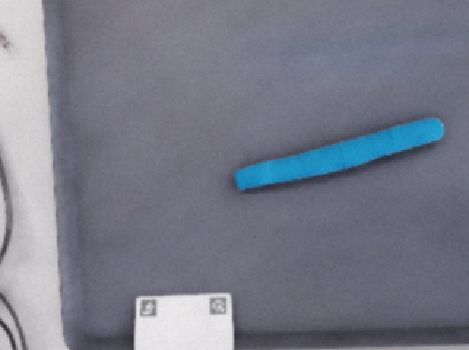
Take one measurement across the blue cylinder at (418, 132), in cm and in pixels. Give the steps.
True span: about 5.6 cm
Edges: (393, 140), (442, 126)
Span in pixels = sqrt((442 - 393)^2 + (140 - 126)^2) = 51 px
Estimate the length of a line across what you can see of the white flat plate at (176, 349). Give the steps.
True span: about 12.0 cm
Edges: (134, 338), (233, 333)
Span in pixels = sqrt((233 - 134)^2 + (338 - 333)^2) = 99 px
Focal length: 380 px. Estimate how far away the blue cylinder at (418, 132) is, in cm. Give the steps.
Depth = focal length * true span / span in pixels = 380 * 5.6 / 51 = 41.7 cm
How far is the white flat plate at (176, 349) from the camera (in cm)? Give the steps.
Depth = focal length * true span / span in pixels = 380 * 12.0 / 99 = 46.1 cm
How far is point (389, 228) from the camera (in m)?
0.453
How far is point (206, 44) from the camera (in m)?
0.473
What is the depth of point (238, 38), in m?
0.469
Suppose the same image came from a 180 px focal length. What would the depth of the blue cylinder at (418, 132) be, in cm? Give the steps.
Depth = focal length * true span / span in pixels = 180 * 5.6 / 51 = 19.8 cm
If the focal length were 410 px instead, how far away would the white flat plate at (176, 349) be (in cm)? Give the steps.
Depth = focal length * true span / span in pixels = 410 * 12.0 / 99 = 49.7 cm
